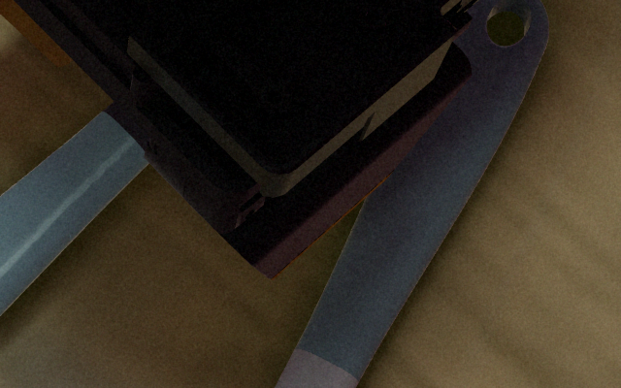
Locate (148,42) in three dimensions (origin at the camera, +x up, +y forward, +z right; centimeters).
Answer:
(2.4, 26.8, -2.5)

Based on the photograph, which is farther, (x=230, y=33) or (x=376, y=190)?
(x=376, y=190)

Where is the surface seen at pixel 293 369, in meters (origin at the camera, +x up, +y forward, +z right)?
(-0.037, 0.355, -0.004)

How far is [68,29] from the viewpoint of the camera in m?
0.281

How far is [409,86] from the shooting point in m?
0.283

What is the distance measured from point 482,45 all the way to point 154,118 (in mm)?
139

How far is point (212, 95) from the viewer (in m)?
0.270

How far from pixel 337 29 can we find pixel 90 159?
0.331ft

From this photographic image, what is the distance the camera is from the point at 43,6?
0.928 feet

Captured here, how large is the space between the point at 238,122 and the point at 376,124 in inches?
1.11

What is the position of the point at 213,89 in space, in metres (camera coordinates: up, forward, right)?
(0.017, 0.271, -0.015)

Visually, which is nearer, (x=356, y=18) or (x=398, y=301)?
(x=356, y=18)

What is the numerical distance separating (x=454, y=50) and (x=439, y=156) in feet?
0.227

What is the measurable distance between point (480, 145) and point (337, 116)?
122 mm

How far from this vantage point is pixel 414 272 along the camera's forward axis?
14.64 inches

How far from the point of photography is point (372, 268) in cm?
36.9

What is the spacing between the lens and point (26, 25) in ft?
1.132

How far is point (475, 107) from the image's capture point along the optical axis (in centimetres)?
39.3

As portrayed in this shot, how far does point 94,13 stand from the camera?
27.6 centimetres

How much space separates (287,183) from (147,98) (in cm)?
3.0

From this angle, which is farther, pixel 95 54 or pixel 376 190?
pixel 376 190
